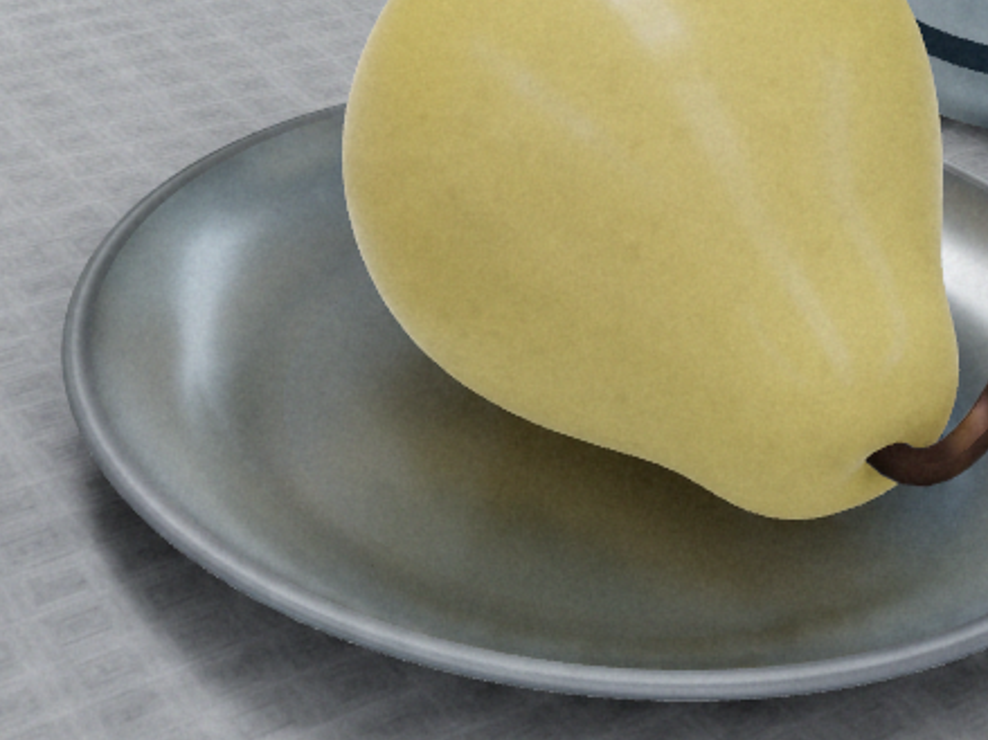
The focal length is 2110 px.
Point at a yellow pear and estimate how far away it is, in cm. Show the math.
Location: (647, 104)
Endpoints: (378, 287), (939, 119)
Span in pixels = √((939 − 378)² + (287 − 119)²) = 586 px
Real span ≈ 7.0 cm
Distance from the camera = focal length × real span / span in pixels = 2110 × 7.0 / 586 = 25.2 cm
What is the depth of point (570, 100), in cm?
23.4
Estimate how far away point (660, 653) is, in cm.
23.3
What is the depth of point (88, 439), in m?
0.24
